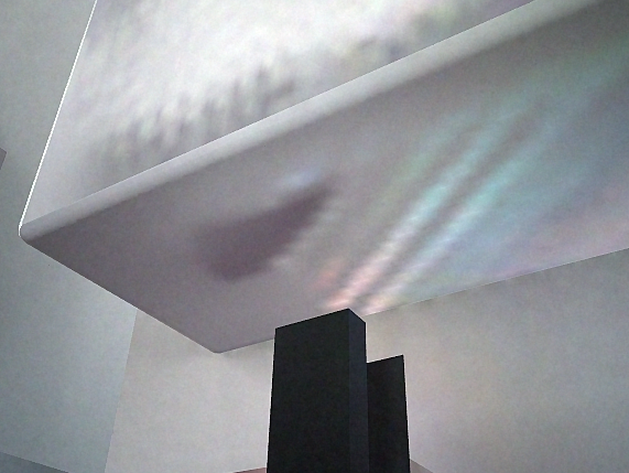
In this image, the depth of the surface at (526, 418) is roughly 12.8 cm.
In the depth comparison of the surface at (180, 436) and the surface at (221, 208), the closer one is the surface at (221, 208).
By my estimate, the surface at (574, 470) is 11.9 cm from the camera.
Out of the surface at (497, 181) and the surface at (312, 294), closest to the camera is the surface at (497, 181).
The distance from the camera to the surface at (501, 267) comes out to 14.2 cm.
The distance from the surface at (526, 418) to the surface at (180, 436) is 9.1 cm.
